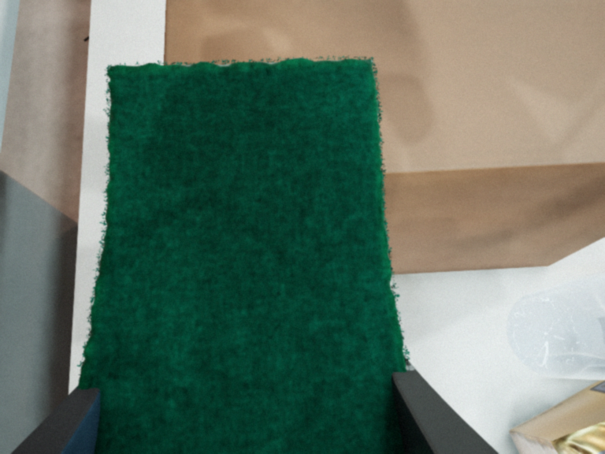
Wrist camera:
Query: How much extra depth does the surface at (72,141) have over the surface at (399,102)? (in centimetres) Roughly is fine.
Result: ~103 centimeters.
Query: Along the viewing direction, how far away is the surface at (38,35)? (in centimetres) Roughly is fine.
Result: ~132 centimeters.
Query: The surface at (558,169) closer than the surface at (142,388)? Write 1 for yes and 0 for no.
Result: 0
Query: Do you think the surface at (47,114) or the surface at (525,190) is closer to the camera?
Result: The surface at (525,190).
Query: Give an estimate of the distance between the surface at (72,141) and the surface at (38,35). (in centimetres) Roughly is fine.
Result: ~38 centimeters.
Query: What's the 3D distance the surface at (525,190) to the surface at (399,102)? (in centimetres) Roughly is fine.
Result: ~7 centimeters.
